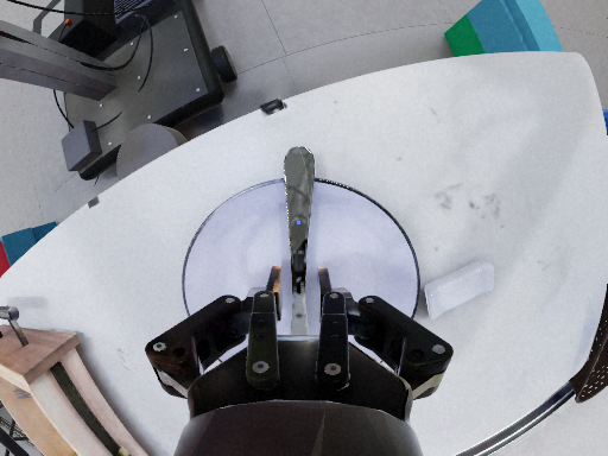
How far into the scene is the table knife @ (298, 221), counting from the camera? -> 6.6 inches.
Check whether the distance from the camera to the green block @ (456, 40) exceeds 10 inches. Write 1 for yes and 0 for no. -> 1
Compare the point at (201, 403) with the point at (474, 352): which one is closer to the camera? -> The point at (201, 403).
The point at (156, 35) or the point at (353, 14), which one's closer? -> The point at (156, 35).
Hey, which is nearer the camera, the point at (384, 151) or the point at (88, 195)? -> The point at (384, 151).
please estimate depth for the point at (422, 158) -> 7.7 inches.
